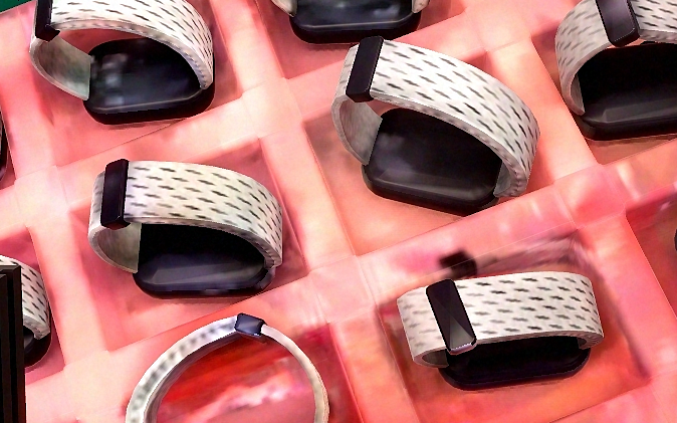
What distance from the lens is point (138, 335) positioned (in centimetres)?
34.1

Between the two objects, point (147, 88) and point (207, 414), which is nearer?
point (207, 414)

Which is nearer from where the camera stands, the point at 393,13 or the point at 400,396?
the point at 400,396

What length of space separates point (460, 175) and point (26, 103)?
16.7 cm

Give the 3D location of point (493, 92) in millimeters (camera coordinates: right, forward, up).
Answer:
(50, 299, 38)

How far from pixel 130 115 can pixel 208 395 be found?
117 millimetres

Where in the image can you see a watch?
(529, 345)

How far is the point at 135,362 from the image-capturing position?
12.15 inches

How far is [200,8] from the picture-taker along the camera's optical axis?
38.0 cm

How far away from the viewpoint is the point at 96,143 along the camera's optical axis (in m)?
0.37

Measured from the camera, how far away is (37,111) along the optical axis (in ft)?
1.15

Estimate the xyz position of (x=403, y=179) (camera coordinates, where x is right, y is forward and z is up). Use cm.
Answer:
(2.4, 33.8, 1.2)

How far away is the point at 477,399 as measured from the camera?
12.59 inches

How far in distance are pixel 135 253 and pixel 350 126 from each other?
0.09m

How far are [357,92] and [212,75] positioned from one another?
8.6 centimetres

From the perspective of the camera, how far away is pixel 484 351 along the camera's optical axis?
0.31 metres

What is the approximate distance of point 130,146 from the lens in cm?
34.1

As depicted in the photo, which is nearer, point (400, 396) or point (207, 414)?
point (400, 396)
